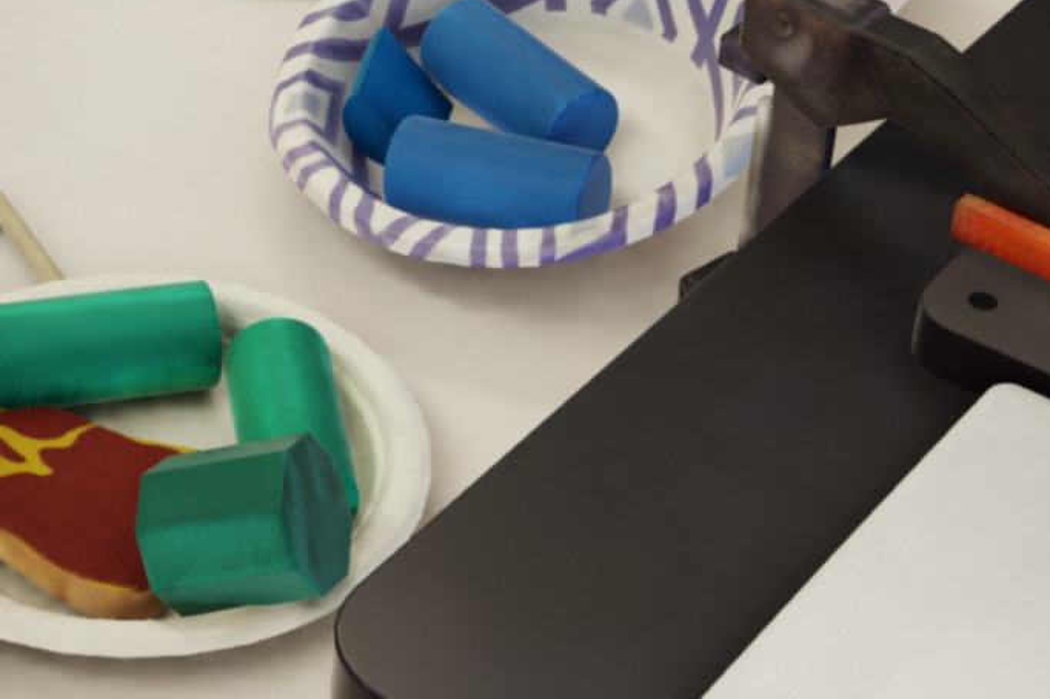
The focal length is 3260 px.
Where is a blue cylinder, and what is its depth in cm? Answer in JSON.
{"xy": [482, 37], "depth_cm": 96.4}
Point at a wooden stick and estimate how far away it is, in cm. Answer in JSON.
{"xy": [36, 259], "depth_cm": 92.0}
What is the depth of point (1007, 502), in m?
0.64
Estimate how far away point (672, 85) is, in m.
0.98
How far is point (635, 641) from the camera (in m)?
0.61
